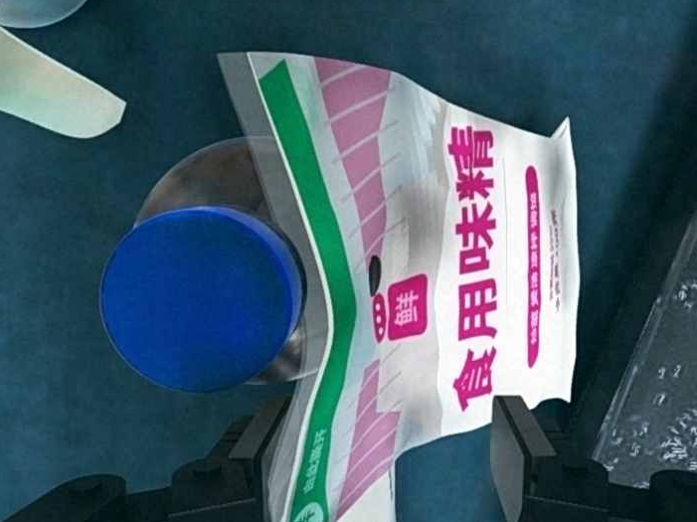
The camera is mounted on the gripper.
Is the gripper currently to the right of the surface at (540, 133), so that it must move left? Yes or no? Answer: No.
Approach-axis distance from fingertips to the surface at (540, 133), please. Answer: Looks like 10.7 centimeters.
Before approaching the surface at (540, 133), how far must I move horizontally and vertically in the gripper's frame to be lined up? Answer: Move 5.9 centimeters right and 8.3 centimeters up.
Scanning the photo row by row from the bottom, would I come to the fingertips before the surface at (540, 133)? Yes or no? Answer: Yes.
